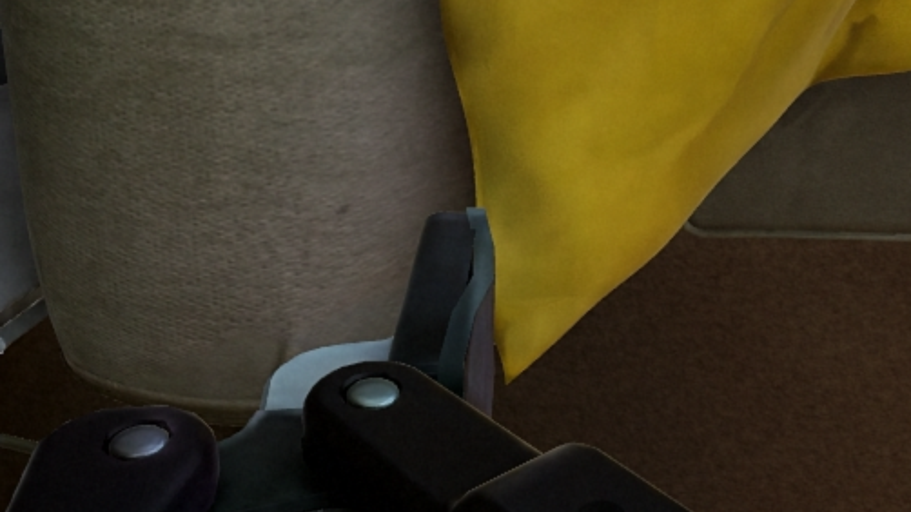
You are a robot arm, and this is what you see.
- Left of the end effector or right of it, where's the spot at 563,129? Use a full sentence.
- In this image, the spot at 563,129 sits on the gripper's left.
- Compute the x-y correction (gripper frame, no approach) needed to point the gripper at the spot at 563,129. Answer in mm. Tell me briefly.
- Shift 36 millimetres left and 128 millimetres down.
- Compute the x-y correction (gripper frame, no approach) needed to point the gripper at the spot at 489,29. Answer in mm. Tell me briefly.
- The gripper should go 65 millimetres left and 83 millimetres down.
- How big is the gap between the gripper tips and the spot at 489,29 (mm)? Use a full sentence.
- Measured at the fingertips, my distance to the spot at 489,29 is 375 millimetres.
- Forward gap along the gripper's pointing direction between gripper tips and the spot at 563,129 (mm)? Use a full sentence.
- The fingertips would draw even with the spot at 563,129 after a forward move of 367 millimetres.
